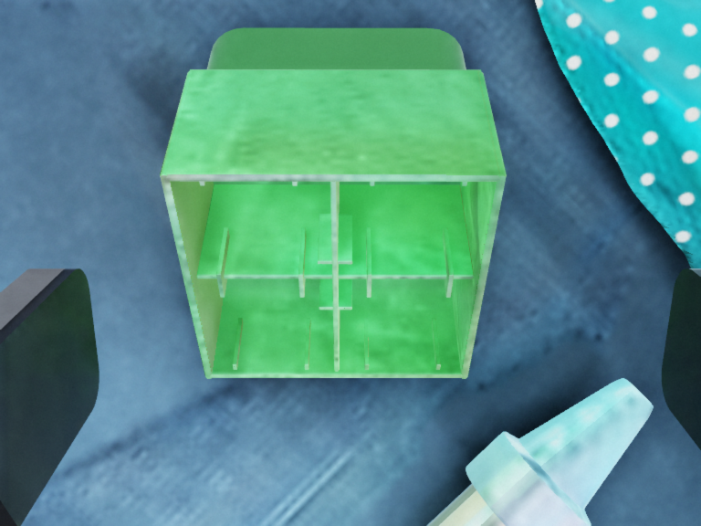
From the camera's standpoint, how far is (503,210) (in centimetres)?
19.8

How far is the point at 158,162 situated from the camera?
7.73 inches

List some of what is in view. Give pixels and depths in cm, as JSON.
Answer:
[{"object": "green holder", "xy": [301, 219], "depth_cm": 17.4}]

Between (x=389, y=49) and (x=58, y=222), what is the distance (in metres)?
0.10

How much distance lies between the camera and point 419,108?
152 millimetres

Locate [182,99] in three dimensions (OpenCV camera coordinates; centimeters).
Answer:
(-3.4, -3.3, 15.4)

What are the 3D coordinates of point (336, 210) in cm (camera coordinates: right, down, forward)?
(-0.3, -1.0, 14.5)

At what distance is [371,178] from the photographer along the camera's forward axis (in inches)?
5.41

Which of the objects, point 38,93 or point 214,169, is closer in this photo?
point 214,169

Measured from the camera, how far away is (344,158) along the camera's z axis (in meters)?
0.14

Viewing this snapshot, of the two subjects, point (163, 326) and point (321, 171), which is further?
point (163, 326)

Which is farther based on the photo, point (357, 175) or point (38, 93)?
point (38, 93)

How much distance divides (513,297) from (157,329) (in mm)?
94

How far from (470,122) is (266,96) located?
4.1 cm

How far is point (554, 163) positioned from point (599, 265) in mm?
29

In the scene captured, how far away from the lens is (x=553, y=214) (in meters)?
0.20

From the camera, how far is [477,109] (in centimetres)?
15.1

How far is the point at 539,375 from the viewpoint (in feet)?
0.66
